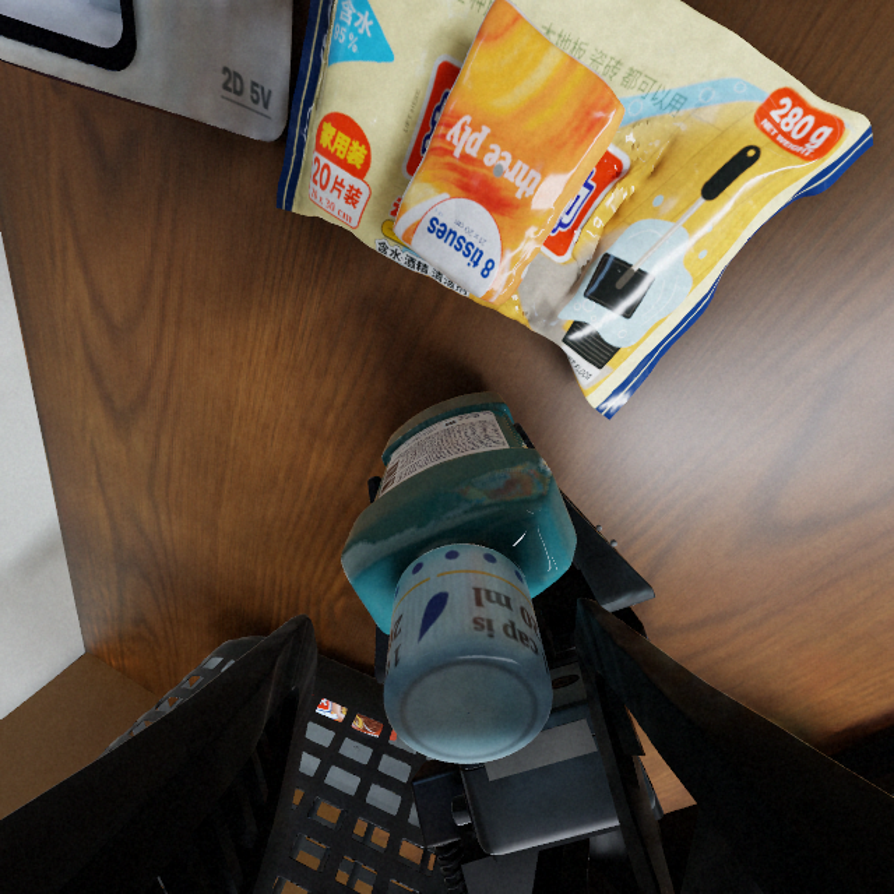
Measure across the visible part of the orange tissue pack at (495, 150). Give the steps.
Physical span ≈ 5.4 cm
Edge pixels: (440, 115), (574, 200)
Span in pixels = √((574 − 440)² + (200 − 115)²) = 159 px
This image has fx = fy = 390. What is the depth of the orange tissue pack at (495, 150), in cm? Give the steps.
Distance = focal length × physical span ÷ span in pixels = 390 × 5.4 ÷ 159 = 13.2 cm
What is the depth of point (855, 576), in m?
0.227
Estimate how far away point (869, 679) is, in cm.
25.3
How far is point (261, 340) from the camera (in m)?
0.272
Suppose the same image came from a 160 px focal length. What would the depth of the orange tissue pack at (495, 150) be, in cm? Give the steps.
Distance = focal length × physical span ÷ span in pixels = 160 × 5.4 ÷ 159 = 5.4 cm
